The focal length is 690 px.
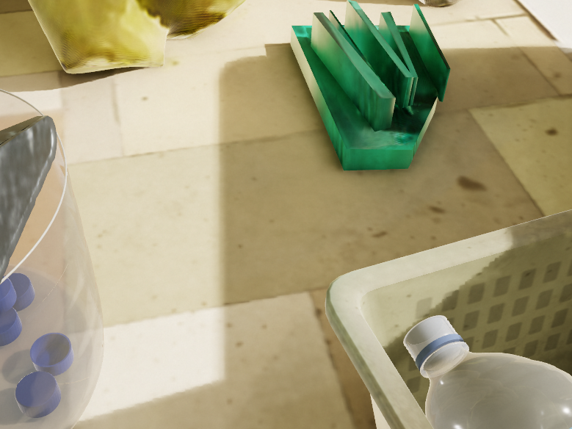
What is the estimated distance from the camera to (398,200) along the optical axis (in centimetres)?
66.9

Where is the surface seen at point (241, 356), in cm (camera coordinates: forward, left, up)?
(54.2, 3.4, -11.1)

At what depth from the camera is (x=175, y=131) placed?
2.394 ft

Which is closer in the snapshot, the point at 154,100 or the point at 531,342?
the point at 531,342

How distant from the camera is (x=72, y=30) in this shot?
28.43 inches

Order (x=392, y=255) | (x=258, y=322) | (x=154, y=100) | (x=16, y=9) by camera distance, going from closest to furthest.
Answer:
(x=258, y=322)
(x=392, y=255)
(x=154, y=100)
(x=16, y=9)

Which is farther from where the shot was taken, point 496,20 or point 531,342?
point 496,20

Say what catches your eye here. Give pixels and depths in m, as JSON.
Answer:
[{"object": "green slatted rack", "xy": [374, 91], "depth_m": 0.674}]

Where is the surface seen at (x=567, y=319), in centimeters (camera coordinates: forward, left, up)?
(50.8, -20.2, -7.5)

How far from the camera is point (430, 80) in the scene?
0.765 metres

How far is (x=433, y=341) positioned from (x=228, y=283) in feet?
0.729

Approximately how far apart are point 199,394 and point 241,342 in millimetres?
55

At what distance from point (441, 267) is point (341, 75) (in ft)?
1.187

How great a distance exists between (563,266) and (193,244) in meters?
0.308

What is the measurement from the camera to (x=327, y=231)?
25.11 inches

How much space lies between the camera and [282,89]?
2.582ft

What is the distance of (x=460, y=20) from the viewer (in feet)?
2.967

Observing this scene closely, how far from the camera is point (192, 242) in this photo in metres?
0.623
